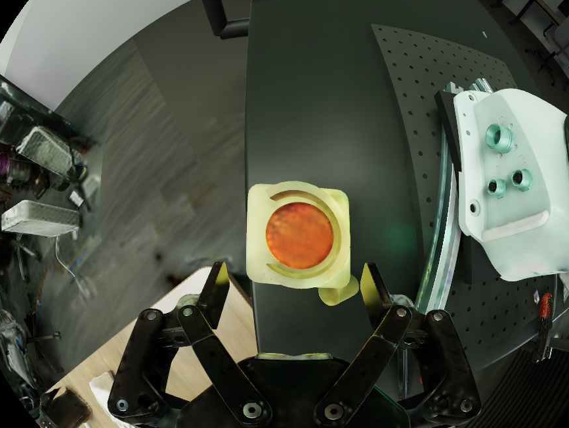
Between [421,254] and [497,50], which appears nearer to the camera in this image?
[421,254]

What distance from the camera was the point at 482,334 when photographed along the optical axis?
0.181 m

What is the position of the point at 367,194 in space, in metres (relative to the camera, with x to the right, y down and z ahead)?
(0.083, -0.020, 0.224)

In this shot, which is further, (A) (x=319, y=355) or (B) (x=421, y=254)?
(B) (x=421, y=254)

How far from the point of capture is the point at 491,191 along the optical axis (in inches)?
5.64

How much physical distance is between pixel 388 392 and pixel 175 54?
2.091 meters

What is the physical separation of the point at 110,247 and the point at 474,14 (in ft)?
6.294

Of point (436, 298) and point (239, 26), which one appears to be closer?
point (436, 298)

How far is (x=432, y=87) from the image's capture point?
224 millimetres

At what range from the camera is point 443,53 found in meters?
0.233

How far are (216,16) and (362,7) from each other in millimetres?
246

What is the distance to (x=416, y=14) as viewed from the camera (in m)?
0.265

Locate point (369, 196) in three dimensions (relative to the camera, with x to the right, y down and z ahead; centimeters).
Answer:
(8.6, -1.7, 22.4)

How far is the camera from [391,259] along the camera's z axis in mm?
214

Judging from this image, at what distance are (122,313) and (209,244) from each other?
0.774 m

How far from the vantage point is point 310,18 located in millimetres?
265

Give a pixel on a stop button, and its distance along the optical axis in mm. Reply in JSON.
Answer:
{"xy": [304, 237], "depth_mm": 132}

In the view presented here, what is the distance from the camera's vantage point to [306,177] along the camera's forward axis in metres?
0.229
